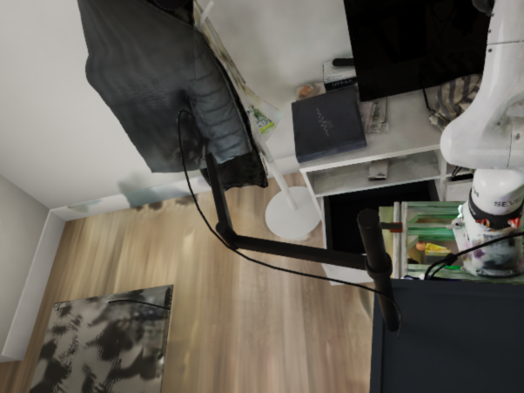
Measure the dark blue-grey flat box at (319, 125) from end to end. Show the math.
True size ≈ 27.2 cm
Opposite edges: (293, 132), (360, 116)
Apparent size = √((360 - 293)² + (132 - 116)²) = 69 px
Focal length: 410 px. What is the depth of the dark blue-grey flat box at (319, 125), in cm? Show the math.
Distance from the camera = focal length × true size / apparent size = 410 × 27.2 / 69 = 161.6 cm
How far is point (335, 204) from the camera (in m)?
1.973
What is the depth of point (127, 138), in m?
2.125
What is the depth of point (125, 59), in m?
1.266
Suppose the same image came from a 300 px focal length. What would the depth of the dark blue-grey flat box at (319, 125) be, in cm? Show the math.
Distance from the camera = focal length × true size / apparent size = 300 × 27.2 / 69 = 118.3 cm
